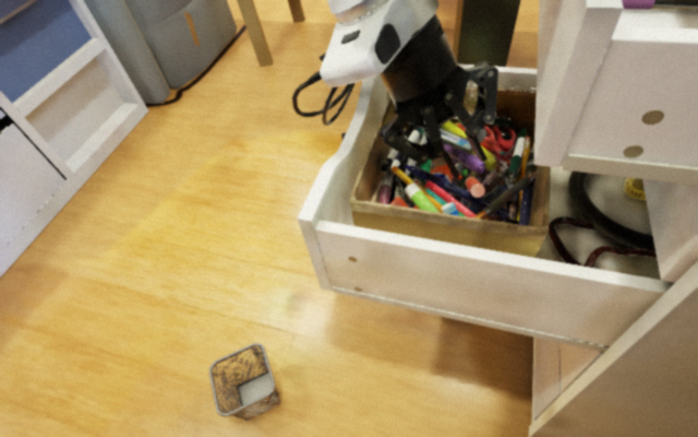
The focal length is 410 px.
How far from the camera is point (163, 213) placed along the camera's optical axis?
1.09 m

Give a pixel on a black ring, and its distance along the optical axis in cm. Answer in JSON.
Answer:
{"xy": [576, 185], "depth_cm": 54.2}

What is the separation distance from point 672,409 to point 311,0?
1867 mm

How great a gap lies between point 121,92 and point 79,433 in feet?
3.35

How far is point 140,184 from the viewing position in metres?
1.17

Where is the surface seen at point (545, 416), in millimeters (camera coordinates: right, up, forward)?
(283, -285, 588)

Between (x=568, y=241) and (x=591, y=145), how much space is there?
0.965 ft

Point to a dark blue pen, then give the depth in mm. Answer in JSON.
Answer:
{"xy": [457, 190], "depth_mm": 488}

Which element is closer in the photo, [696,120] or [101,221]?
[696,120]

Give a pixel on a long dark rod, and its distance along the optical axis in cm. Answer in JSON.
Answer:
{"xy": [503, 200], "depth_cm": 46.4}

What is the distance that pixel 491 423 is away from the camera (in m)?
0.69

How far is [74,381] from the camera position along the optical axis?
821 mm

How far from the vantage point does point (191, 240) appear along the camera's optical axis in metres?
1.02

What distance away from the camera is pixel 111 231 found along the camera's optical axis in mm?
1068

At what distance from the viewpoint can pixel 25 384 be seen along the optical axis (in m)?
0.83

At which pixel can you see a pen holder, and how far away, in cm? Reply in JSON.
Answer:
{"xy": [265, 392], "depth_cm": 76.4}

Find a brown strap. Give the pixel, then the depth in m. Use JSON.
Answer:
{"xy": [569, 258], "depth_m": 0.478}

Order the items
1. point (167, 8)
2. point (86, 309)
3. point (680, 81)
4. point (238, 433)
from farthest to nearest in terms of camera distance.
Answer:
1. point (167, 8)
2. point (86, 309)
3. point (238, 433)
4. point (680, 81)

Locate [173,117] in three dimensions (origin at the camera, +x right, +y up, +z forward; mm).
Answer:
(-582, 336, 1359)

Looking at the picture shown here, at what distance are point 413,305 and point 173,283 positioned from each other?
0.68 metres

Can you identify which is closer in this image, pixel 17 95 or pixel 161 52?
pixel 17 95

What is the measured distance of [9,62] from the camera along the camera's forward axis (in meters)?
0.98
